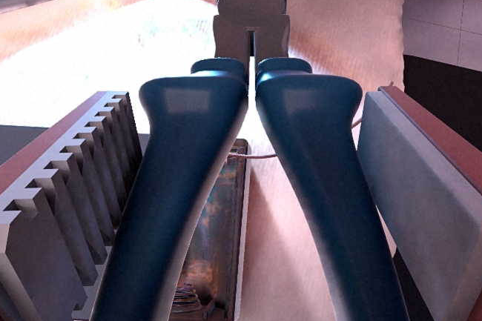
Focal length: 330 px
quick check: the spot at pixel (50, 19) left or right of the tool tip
left

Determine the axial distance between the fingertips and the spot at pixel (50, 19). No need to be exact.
~14 cm

